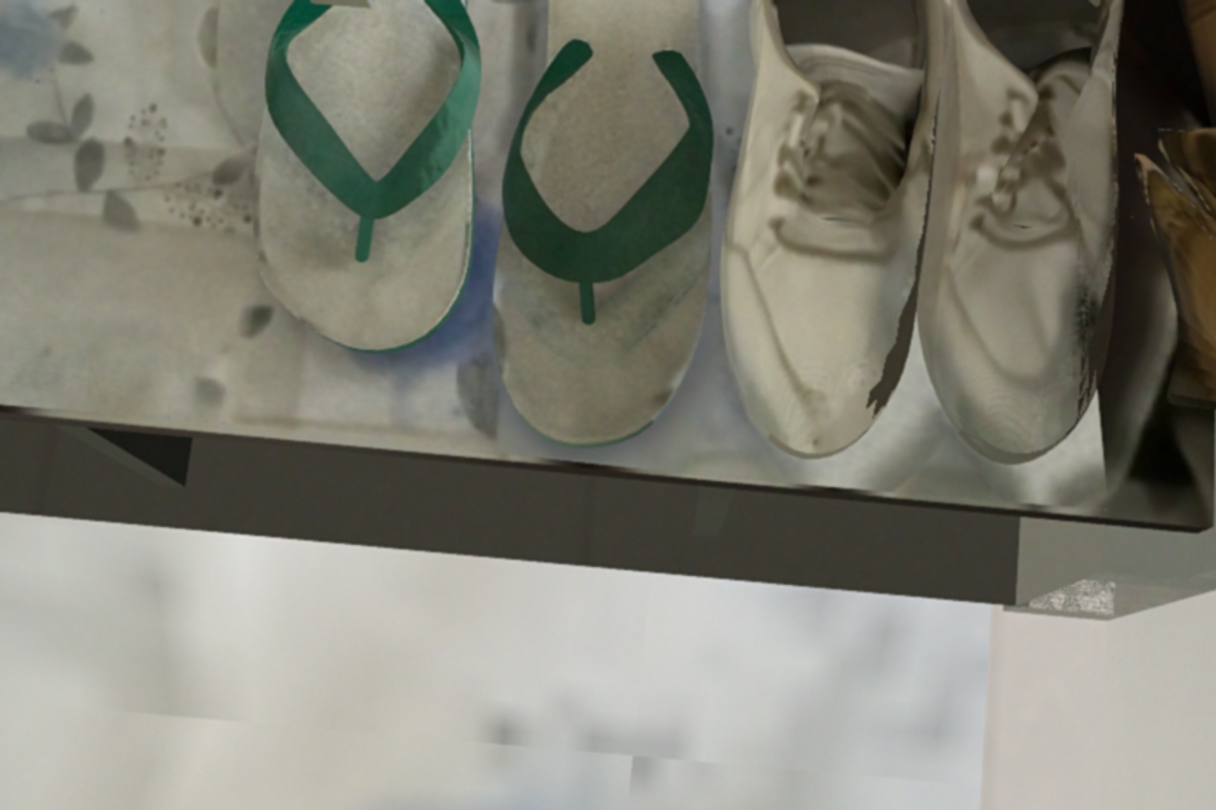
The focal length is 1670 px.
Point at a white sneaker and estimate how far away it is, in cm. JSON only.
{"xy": [831, 228], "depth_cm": 80.3}
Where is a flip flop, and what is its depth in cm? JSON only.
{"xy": [565, 307], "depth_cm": 84.2}
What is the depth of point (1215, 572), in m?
1.01
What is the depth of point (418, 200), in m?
0.83
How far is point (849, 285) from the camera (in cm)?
80.4
